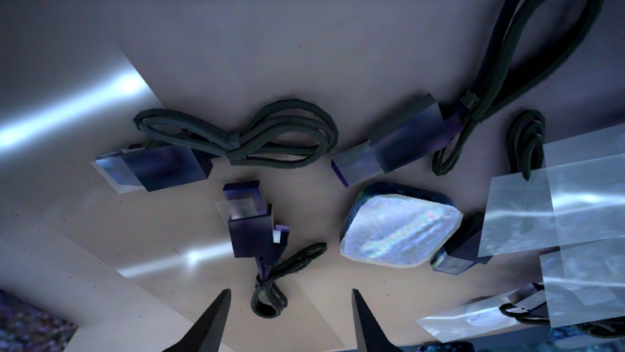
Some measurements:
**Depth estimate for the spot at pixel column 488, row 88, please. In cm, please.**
7.0 centimeters

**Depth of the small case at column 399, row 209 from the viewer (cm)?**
9.7 centimeters

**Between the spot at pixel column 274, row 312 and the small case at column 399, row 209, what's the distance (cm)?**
9.7 centimeters

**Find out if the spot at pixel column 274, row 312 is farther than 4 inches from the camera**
yes

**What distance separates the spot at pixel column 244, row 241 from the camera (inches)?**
4.3 inches

